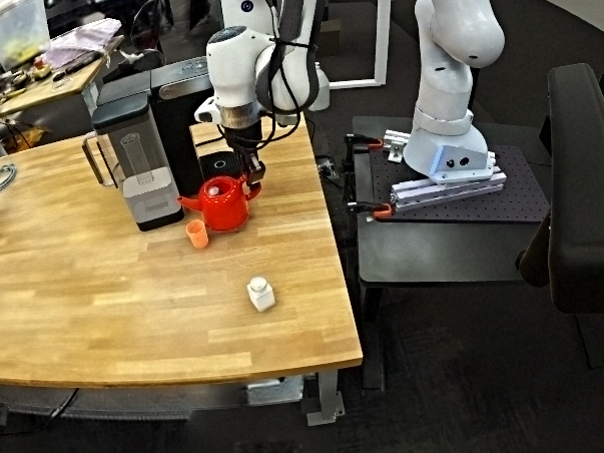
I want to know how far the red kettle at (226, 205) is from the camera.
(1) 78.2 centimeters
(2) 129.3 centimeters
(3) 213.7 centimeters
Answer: (1)
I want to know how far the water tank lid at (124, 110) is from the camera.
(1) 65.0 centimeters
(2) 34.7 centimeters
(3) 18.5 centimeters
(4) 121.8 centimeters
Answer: (1)
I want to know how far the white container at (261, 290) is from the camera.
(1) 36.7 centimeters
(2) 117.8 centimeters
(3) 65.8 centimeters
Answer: (3)
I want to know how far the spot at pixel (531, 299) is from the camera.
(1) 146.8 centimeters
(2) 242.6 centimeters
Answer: (1)
